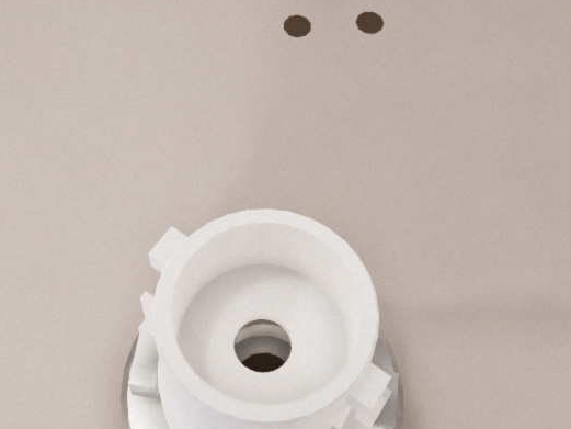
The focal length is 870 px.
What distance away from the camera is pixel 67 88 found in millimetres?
217

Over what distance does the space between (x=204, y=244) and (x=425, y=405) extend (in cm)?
7.2

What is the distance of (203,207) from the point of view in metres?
0.205

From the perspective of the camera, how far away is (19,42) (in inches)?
8.77

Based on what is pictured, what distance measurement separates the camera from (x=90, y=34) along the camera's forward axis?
225 mm

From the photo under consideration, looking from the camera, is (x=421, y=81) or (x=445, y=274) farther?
(x=421, y=81)

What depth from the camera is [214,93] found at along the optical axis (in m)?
0.219

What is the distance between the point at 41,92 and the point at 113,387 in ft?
0.255

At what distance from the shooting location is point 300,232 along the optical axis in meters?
0.143

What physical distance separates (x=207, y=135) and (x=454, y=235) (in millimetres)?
63

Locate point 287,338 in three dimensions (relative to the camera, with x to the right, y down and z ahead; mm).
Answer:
(0, 24, 172)

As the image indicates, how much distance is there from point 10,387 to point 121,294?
0.030 metres

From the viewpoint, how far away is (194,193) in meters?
0.206

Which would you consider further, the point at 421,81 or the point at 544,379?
the point at 421,81

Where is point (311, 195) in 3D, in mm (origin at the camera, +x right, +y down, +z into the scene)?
(6, -5, 208)

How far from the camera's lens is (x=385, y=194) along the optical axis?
209 mm
